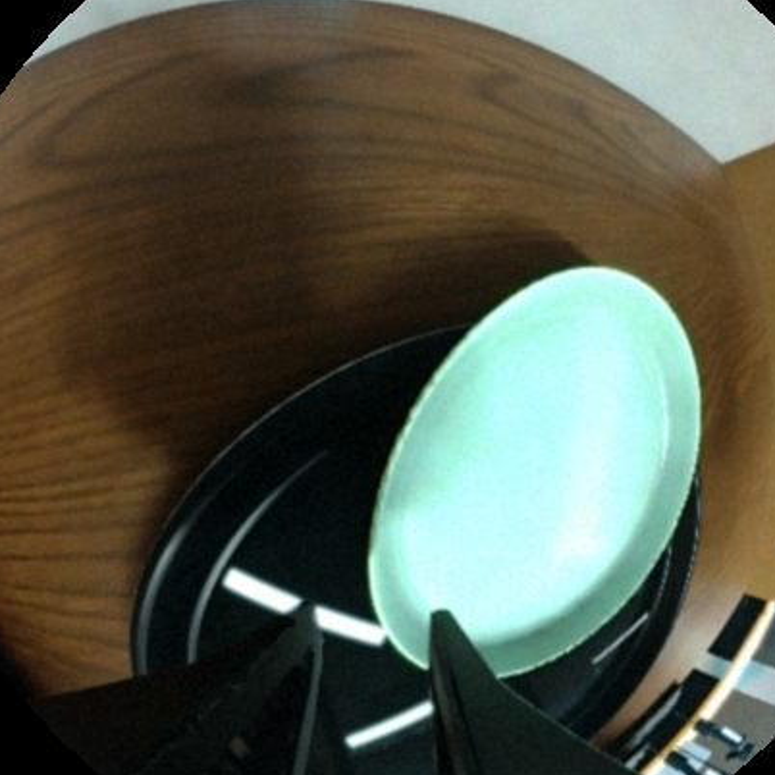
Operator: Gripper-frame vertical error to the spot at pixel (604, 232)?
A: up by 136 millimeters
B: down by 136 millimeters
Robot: A
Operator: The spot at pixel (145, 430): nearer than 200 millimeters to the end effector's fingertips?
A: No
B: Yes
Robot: B
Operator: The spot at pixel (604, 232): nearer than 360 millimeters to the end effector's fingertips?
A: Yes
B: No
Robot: A
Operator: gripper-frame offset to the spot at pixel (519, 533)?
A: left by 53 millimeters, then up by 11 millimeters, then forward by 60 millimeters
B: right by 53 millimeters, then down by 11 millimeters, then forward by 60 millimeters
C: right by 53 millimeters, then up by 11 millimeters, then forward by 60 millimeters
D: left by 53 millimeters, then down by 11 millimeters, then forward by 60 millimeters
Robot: B
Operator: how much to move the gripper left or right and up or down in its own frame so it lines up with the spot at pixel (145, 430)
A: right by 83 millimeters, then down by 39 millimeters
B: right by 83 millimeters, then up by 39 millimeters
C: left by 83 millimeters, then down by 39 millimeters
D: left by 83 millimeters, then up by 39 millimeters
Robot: D
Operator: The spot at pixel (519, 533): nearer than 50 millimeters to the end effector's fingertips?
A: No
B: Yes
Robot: A
